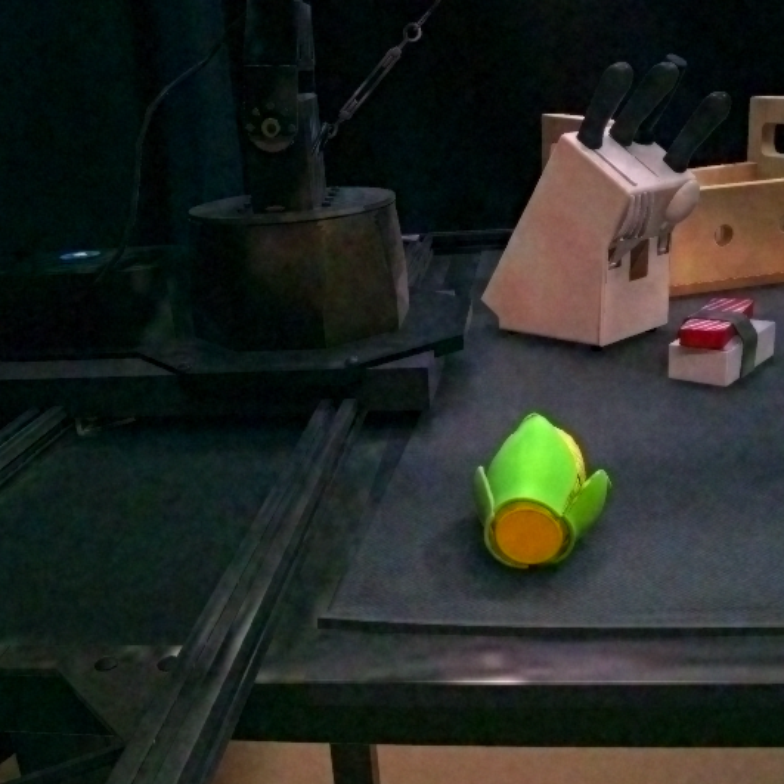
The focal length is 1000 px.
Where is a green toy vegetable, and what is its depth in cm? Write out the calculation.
Pixel: (538, 482)
Opposite edges: (488, 550), (572, 455)
Size in the image = √((572 − 488)² + (550 − 455)²) = 127 px
Real size ≈ 5.0 cm
Depth = focal length × real size / size in the image = 1000 × 5.0 / 127 = 39.4 cm
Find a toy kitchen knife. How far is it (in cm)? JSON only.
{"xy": [632, 111], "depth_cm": 61.9}
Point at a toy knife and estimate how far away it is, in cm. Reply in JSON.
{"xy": [623, 77], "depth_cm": 58.1}
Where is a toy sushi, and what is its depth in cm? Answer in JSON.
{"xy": [756, 334], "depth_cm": 58.8}
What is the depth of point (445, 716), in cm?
33.3
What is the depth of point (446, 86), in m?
0.978
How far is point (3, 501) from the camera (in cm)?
49.8
